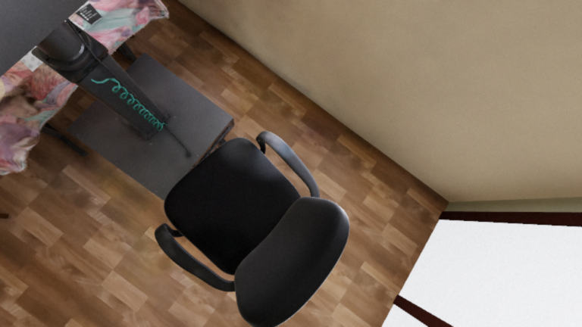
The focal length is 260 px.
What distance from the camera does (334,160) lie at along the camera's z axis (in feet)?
6.385

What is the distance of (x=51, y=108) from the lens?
1.223 metres

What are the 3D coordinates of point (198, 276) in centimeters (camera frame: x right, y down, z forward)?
(-35.3, 43.4, 101.4)

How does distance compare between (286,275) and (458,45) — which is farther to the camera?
(458,45)

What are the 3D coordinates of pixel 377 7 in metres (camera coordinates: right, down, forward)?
(0.342, -0.619, 1.051)

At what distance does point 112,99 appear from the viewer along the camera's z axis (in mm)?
987

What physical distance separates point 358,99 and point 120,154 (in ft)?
4.470

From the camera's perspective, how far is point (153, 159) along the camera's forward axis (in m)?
1.364

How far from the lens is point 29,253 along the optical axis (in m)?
1.570

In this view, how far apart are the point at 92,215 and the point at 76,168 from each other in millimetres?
321

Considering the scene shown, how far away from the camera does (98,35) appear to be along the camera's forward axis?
1.159 meters

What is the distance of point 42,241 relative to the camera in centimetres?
158.9

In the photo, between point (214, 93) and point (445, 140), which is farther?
point (214, 93)

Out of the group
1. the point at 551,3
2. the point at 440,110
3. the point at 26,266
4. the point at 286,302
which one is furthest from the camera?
the point at 26,266

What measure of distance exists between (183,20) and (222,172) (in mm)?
1378

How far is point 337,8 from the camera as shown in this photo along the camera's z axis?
3.833 feet

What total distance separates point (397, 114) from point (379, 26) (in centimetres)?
56.5
